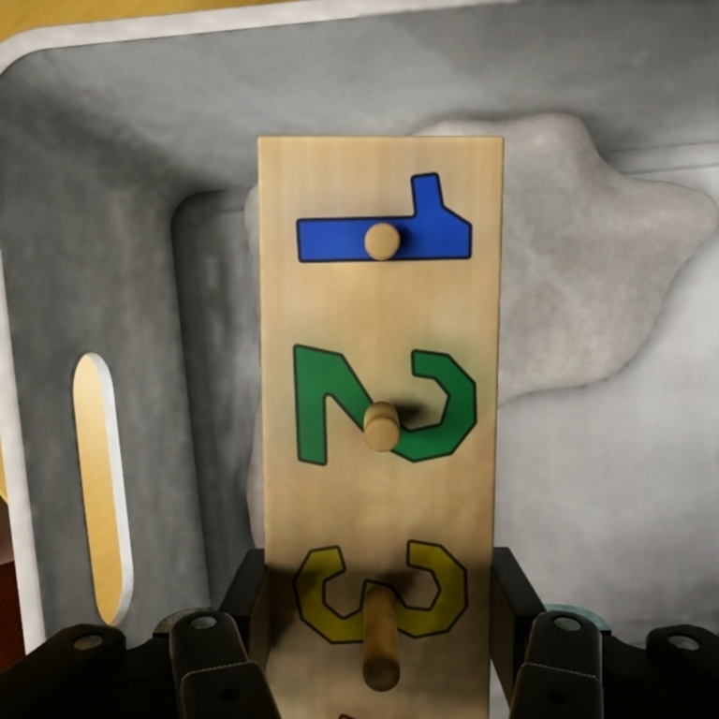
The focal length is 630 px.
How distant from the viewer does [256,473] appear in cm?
32.5

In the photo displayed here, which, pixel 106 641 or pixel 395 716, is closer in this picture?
pixel 106 641

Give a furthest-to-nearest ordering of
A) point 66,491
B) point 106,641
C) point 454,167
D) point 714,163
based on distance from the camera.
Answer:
point 714,163, point 66,491, point 454,167, point 106,641

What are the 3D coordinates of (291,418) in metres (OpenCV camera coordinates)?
(-0.015, 0.013, 0.143)

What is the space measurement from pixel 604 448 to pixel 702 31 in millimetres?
205

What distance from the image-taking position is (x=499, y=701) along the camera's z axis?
0.309 metres

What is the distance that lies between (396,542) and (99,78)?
174mm

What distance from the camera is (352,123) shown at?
26.6cm

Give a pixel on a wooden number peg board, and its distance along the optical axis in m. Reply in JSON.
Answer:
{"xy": [377, 279], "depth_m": 0.140}

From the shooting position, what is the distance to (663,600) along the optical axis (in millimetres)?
346

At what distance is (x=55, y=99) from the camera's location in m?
0.210

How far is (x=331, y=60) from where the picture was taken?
210 mm

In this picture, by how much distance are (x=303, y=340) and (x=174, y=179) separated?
207mm

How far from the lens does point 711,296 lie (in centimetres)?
34.1

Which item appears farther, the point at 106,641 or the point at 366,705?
the point at 366,705

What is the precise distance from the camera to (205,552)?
0.346m

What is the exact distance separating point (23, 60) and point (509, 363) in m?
0.244

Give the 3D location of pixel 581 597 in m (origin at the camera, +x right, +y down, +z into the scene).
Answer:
(0.121, 0.130, 0.345)
